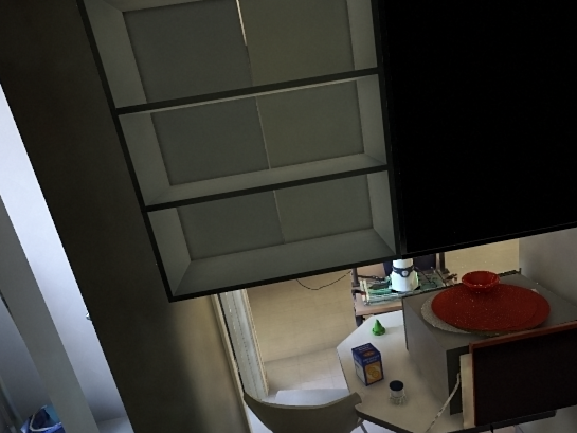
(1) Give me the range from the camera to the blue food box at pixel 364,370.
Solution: about 1.71 m
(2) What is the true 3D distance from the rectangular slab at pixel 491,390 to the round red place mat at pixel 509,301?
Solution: about 0.37 m
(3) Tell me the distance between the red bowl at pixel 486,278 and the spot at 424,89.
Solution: about 0.97 m
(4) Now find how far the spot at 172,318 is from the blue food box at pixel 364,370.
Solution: about 0.87 m
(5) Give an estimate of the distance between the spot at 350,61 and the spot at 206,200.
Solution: about 0.65 m
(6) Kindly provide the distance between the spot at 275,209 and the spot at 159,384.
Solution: about 0.69 m
